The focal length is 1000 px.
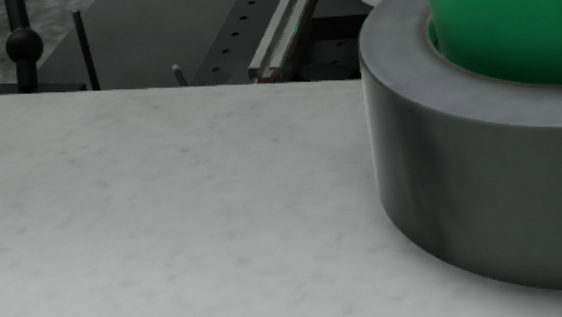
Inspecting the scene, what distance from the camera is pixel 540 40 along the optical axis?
0.829 ft

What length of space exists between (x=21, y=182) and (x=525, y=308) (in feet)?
0.605

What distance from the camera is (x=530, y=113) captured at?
24.6 cm

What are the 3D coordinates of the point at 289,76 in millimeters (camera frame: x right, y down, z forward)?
(5, -48, 593)

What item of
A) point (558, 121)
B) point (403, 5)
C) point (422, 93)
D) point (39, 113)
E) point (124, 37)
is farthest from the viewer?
point (124, 37)

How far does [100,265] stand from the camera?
0.305 m

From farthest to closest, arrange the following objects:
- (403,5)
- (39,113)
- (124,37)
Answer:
(124,37) → (39,113) → (403,5)

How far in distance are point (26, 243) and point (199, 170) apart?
2.52 inches

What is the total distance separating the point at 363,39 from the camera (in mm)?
294

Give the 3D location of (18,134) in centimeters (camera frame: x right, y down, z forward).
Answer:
(-10.3, -0.9, 38.6)

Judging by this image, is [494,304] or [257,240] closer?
[494,304]

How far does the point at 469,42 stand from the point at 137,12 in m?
0.535

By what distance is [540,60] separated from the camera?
0.841ft

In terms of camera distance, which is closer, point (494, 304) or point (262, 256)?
point (494, 304)

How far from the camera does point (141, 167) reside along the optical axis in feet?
1.150

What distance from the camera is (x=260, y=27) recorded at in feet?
2.220

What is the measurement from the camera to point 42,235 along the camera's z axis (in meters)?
0.324

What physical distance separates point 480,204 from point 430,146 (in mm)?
19

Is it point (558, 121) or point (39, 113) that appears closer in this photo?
point (558, 121)

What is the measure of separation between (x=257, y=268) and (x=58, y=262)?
0.066 meters

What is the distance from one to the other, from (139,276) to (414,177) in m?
0.087

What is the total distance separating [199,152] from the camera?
0.353 m

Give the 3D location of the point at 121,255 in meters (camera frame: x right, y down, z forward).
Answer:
(-0.050, 0.030, 0.308)
